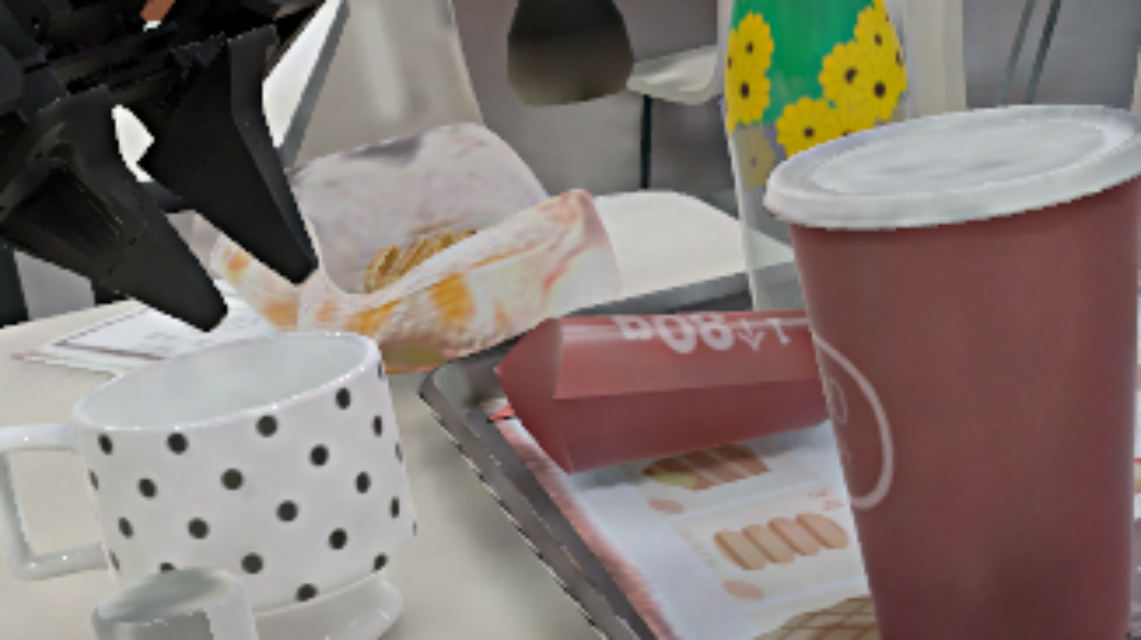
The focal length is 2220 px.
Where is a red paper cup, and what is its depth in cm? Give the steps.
Position in the image: (939, 431)
Edge pixels: (840, 456), (1136, 414)
Size in pixels = √((1136 − 840)² + (456 − 414)²) = 299 px
Actual size ≈ 6.9 cm
Distance from the camera = focal length × actual size / size in pixels = 2220 × 6.9 / 299 = 51.2 cm
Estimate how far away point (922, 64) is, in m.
2.064
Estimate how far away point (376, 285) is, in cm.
94.5
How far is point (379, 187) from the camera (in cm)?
98.1
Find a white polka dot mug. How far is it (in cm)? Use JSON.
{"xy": [190, 477], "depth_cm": 60.6}
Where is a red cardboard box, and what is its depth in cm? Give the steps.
Position in the image: (572, 393)
Edge pixels: (647, 315), (673, 453)
Size in pixels = √((673 − 647)² + (453 − 315)²) = 140 px
Actual size ≈ 4.6 cm
Distance from the camera = focal length × actual size / size in pixels = 2220 × 4.6 / 140 = 72.9 cm
